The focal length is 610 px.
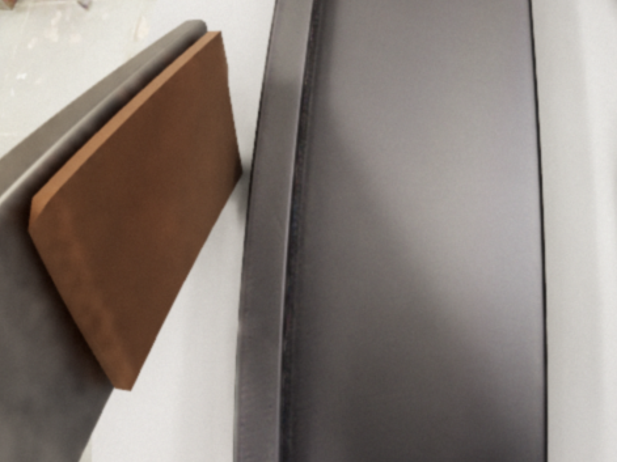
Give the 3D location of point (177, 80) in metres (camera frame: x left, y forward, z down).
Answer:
(0.017, 0.073, -0.018)

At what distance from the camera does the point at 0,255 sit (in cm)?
4.7

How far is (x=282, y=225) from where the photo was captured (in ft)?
0.292

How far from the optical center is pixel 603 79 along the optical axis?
0.101 meters

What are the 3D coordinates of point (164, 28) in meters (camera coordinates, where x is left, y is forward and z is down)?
(0.030, 0.114, -0.039)

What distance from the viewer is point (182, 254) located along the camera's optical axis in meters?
0.077

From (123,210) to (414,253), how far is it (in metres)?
0.044

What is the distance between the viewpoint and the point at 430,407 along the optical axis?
83 mm

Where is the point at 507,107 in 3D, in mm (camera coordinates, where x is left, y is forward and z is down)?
(-31, 90, -19)

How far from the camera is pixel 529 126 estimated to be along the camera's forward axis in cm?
8.8

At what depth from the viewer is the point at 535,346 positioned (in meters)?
0.081

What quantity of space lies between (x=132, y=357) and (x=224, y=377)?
3.5 cm

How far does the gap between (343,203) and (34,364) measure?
5.4cm

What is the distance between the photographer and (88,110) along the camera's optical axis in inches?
2.38

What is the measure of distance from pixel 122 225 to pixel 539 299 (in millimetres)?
57

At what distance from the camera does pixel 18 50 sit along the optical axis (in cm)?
121.6
